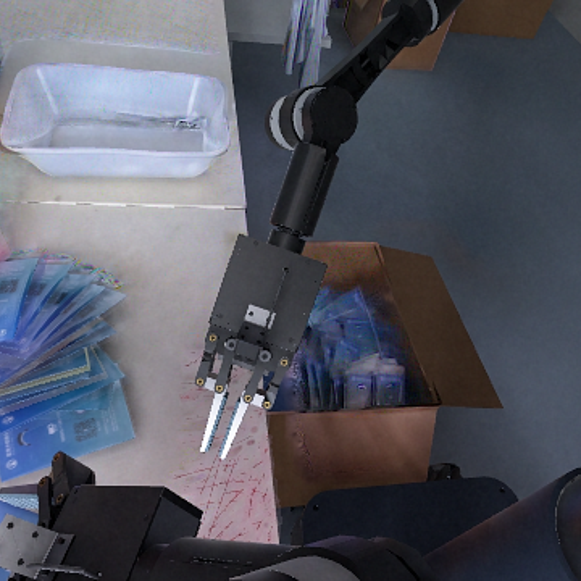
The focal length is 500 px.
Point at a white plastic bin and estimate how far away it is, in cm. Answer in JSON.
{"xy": [96, 134], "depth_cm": 88.8}
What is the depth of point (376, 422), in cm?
108.5
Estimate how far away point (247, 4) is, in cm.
201.5
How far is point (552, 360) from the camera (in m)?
1.705
